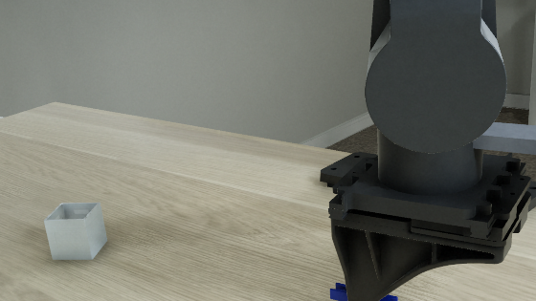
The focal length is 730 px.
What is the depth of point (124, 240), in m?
0.67
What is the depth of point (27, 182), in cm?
84.8
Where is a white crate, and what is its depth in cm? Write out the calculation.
Location: (63, 230)
Edges: (45, 231), (105, 231)
Size in pixels = 105 - 45 = 60 px
True size ≈ 5.4 cm
Depth = focal length * true size / size in pixels = 730 * 5.4 / 60 = 65.7 cm
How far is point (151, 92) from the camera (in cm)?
236.5
